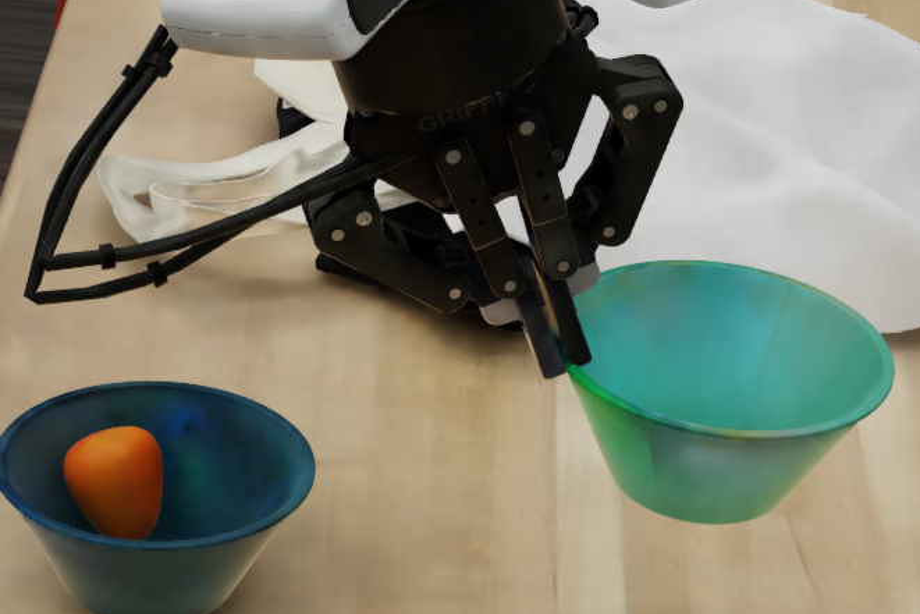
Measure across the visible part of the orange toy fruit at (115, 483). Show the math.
True size ≈ 3.6 cm
Edge pixels: (66, 483), (162, 483)
Size in the image = 162 − 66 = 96 px
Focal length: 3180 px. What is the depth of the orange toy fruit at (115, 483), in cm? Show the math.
Depth = focal length × true size ÷ size in the image = 3180 × 3.6 ÷ 96 = 119.2 cm
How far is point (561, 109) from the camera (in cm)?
101.8
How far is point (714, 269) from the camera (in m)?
1.147
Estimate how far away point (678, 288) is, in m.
1.145
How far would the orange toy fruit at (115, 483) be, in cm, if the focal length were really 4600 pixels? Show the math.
Depth = focal length × true size ÷ size in the image = 4600 × 3.6 ÷ 96 = 172.5 cm
